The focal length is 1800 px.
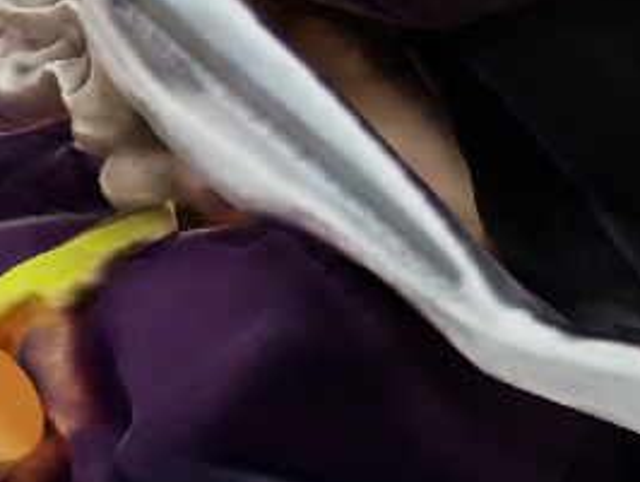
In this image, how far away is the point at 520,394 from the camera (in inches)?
16.45

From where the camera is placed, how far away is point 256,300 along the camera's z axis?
41.5cm

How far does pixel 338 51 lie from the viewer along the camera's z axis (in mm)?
528

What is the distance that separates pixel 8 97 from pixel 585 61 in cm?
15.6

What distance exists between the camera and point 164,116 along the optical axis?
16.99 inches

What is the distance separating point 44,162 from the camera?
48.3 cm

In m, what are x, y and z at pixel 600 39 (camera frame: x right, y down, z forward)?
(0.076, -0.054, 0.483)

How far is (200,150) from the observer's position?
1.398 ft

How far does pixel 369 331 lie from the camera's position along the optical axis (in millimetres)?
413

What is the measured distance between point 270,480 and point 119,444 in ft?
0.117

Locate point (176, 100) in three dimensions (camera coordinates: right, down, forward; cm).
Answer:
(-3.4, -3.4, 43.0)

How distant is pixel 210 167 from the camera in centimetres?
42.5

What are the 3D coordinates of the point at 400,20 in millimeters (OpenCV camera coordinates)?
(22, -60, 488)

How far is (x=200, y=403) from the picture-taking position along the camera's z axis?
391 mm
